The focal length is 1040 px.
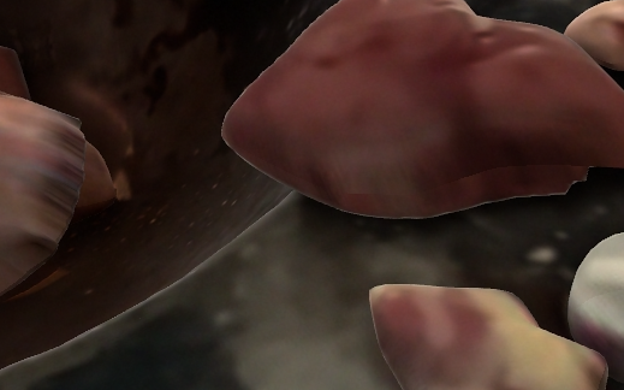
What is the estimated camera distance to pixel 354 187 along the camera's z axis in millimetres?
205

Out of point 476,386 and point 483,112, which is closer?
point 476,386

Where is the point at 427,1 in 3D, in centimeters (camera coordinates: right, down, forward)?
(2.6, -4.4, 23.3)

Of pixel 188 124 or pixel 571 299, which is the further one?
pixel 188 124

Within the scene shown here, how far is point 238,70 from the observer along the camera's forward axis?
457 mm

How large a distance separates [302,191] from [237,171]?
0.207m

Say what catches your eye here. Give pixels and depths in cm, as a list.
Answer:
- red chicken liver (491, 117): 20.5 cm

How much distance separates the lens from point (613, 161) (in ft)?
0.675

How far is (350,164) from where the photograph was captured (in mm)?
205

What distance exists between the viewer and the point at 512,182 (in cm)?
20.6

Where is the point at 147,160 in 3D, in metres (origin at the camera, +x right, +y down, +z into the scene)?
(-0.074, -0.015, 0.469)

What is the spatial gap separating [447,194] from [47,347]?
0.224 meters

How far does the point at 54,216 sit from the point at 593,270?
19.0cm

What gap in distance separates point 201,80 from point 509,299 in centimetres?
30.6

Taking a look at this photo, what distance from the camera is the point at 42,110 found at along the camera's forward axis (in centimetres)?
35.0

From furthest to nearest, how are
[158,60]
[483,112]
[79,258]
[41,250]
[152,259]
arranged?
[158,60] > [79,258] > [152,259] > [41,250] > [483,112]

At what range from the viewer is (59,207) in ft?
1.073

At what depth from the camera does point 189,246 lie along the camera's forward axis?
0.399 meters
